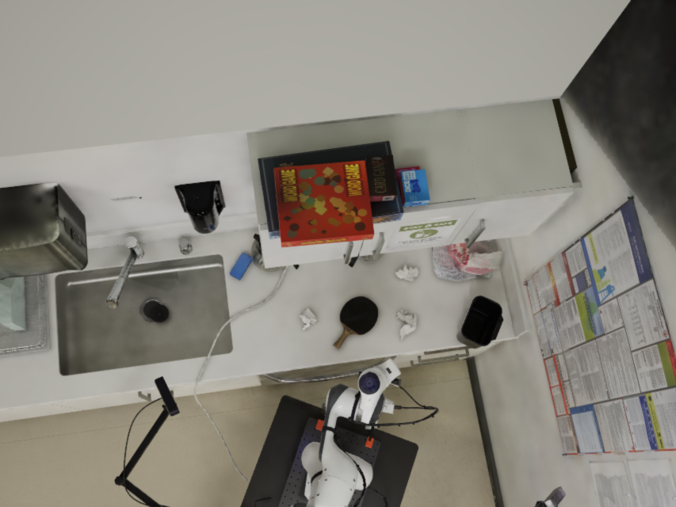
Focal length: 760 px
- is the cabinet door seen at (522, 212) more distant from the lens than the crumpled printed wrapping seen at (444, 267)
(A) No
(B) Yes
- A
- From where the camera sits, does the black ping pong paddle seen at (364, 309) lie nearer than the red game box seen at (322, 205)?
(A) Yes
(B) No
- B
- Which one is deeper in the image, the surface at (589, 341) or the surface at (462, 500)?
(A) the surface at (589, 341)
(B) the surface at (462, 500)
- B
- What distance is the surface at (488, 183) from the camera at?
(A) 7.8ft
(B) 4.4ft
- A
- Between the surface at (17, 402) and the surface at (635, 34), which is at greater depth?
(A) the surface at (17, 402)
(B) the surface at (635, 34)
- A
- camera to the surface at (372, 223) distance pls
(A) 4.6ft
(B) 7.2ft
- B
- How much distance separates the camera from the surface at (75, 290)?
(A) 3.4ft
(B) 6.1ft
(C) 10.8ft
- C
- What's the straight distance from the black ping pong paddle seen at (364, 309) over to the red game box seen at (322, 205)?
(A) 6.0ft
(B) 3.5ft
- B
